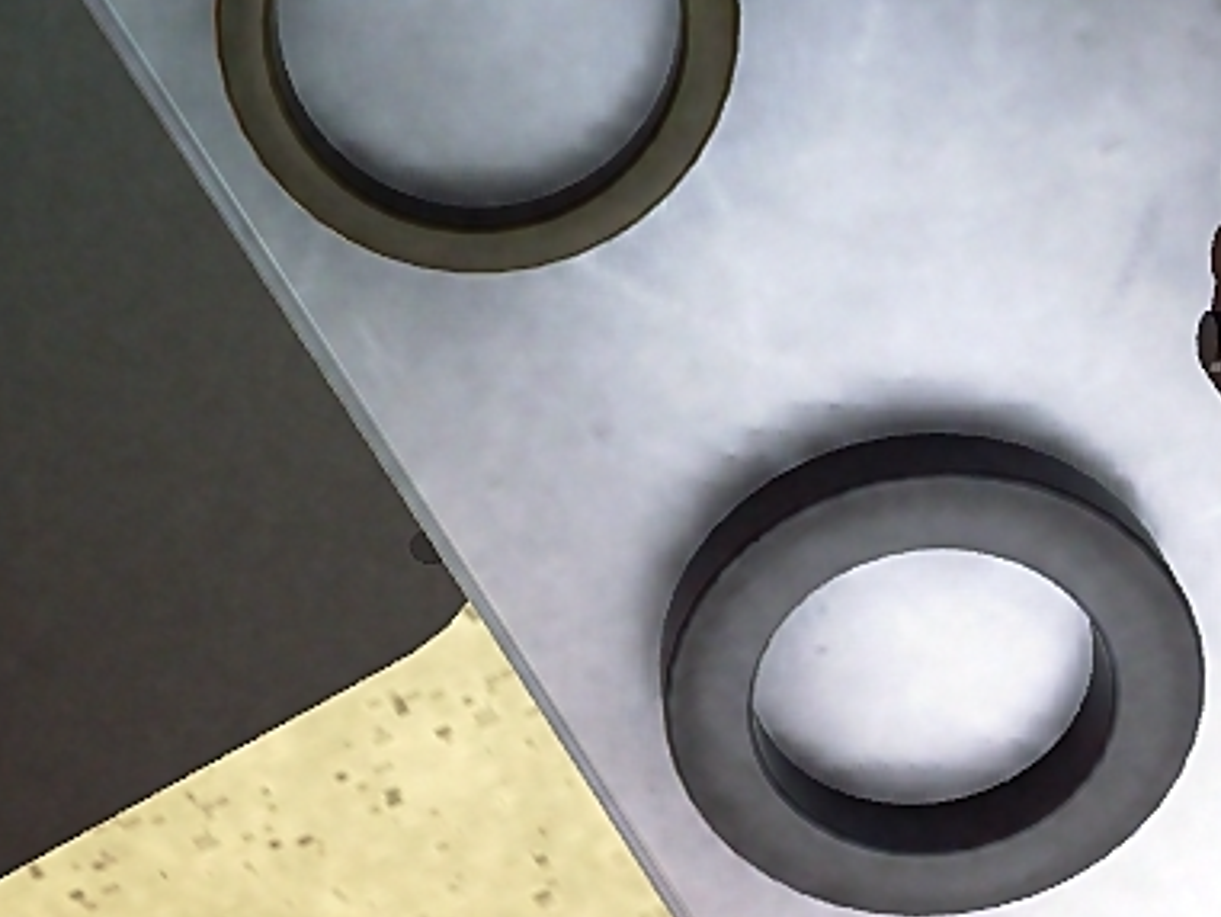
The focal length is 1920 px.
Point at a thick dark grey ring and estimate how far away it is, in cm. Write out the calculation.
Position in the image: (911, 498)
Edges: (660, 674), (1204, 674)
Span in the image = 1204 - 660 = 544 px
Physical span ≈ 4.1 cm
Depth = focal length * physical span / span in the image = 1920 * 4.1 / 544 = 14.5 cm
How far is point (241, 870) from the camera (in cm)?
115.3
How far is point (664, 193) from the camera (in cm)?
13.5
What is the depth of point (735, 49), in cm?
13.1
